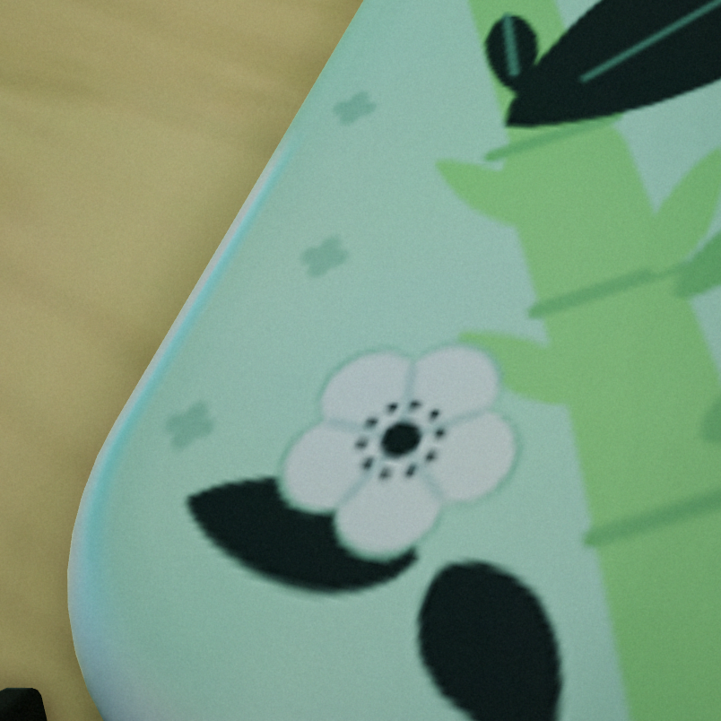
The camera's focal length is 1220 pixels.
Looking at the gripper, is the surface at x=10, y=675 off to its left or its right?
Easy: left.
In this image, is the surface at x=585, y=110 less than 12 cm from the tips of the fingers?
yes
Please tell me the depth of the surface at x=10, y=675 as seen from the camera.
About 12.5 cm.
